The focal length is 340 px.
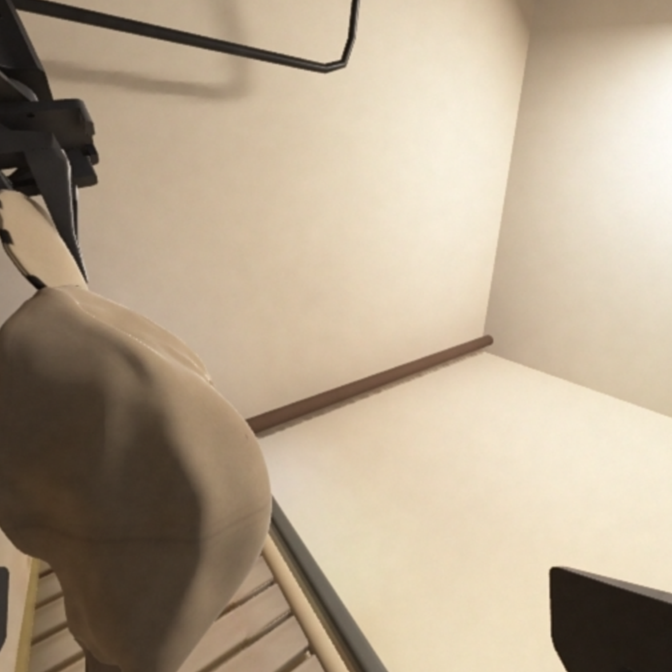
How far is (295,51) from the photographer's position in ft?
3.539

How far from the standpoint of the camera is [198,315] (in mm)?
1136

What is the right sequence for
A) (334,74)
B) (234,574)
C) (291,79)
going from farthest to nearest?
(334,74) > (291,79) > (234,574)

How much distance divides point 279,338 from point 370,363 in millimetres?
532

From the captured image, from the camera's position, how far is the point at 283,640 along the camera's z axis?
70.1 centimetres

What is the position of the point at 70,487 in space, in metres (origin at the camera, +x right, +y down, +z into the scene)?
(-0.092, 0.052, 0.115)

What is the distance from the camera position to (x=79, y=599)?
119 mm

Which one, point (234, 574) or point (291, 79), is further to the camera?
point (291, 79)

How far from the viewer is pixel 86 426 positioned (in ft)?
0.389

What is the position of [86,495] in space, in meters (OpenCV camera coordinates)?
(-0.087, 0.055, 0.116)

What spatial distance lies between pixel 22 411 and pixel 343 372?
1.502m

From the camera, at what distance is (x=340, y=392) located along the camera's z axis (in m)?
1.539

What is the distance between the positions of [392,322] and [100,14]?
1.392m

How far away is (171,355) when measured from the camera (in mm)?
172

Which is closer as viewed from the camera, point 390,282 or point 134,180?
point 134,180

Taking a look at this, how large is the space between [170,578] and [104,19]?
0.981 metres

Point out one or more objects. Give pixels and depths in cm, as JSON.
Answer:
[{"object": "beige cap", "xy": [95, 388], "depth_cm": 12.1}]

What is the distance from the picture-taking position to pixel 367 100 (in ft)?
4.181
